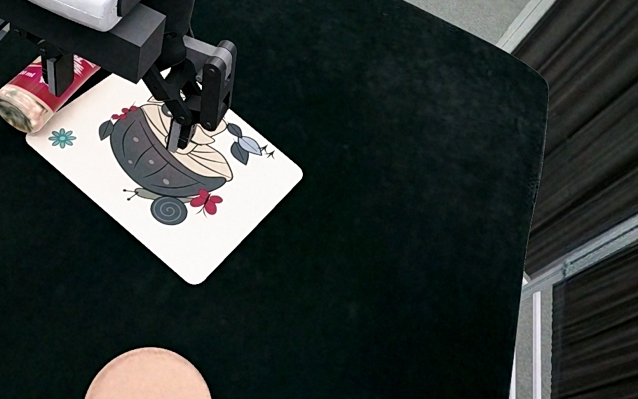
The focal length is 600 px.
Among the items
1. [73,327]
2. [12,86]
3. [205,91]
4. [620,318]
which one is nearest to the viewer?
[205,91]

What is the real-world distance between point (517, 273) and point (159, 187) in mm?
467

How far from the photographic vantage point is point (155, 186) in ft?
2.242

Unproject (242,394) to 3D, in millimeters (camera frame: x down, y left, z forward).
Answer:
(199, 78, 609)

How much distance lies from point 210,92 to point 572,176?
1.137m

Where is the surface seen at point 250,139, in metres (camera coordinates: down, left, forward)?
(-0.075, 0.087, 0.752)

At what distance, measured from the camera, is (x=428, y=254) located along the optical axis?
75.6 cm

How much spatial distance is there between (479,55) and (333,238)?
1.440ft

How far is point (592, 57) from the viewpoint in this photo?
1171 mm

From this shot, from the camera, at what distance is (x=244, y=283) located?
26.18 inches

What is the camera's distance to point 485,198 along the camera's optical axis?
0.827 metres

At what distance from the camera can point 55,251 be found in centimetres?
61.9

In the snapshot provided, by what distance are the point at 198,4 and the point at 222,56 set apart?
20.79 inches

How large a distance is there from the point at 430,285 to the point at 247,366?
249 millimetres

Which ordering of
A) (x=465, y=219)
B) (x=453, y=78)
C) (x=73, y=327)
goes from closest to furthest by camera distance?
1. (x=73, y=327)
2. (x=465, y=219)
3. (x=453, y=78)

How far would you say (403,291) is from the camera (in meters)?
0.721

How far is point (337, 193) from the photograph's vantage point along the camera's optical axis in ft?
2.486

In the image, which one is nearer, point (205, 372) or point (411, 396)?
point (205, 372)

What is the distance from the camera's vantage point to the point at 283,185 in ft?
2.414

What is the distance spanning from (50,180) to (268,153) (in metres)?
0.257

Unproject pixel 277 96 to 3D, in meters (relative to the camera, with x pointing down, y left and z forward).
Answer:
(-0.139, 0.055, 0.802)

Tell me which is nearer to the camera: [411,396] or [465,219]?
[411,396]

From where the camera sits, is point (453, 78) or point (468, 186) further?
point (453, 78)
